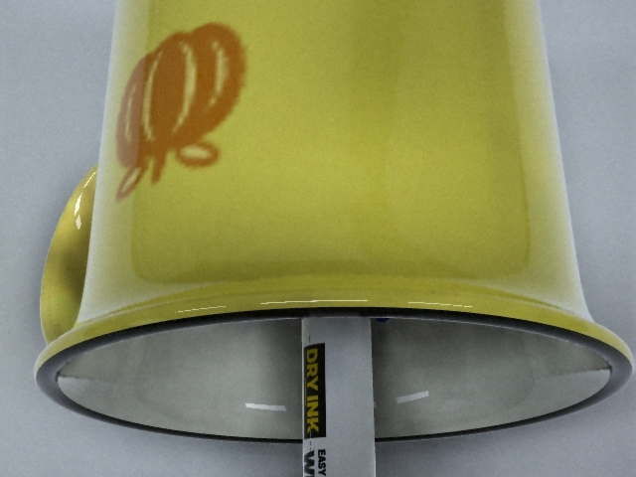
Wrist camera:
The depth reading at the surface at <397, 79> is 10.1 cm.
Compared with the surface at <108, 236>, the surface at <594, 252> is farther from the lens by 7.8 cm.
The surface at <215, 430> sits 15.8 cm from the camera.
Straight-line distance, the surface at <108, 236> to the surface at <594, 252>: 12.9 cm.
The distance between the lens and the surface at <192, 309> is 8.3 cm.
